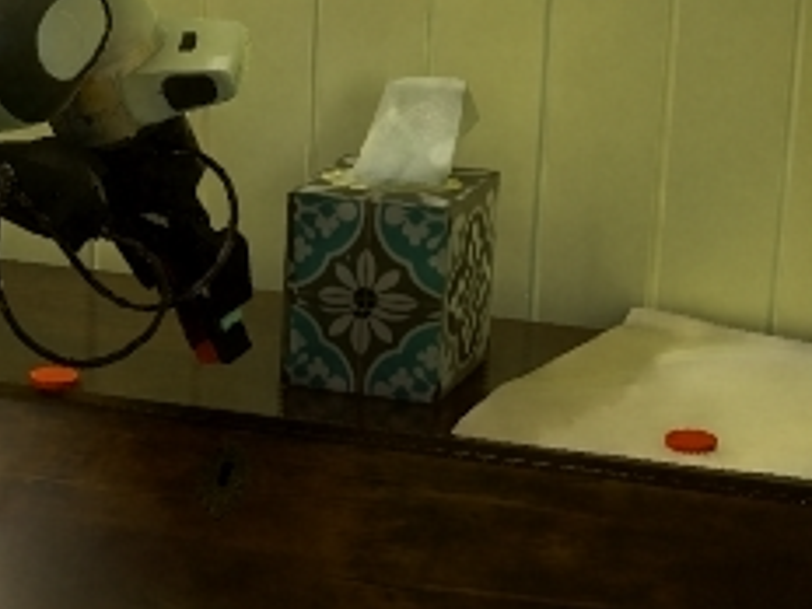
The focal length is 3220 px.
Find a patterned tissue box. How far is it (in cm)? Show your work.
Location: (358, 327)
Opposite edges: (380, 395), (400, 80)
Apparent size = √((400 - 380)² + (395 - 80)²) = 316 px
True size ≈ 20.5 cm
Depth = focal length × true size / apparent size = 3220 × 20.5 / 316 = 208.9 cm
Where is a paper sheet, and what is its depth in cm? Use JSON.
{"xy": [810, 411], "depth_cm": 207.5}
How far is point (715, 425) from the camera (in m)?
2.046
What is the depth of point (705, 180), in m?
2.204
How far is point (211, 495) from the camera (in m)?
2.033
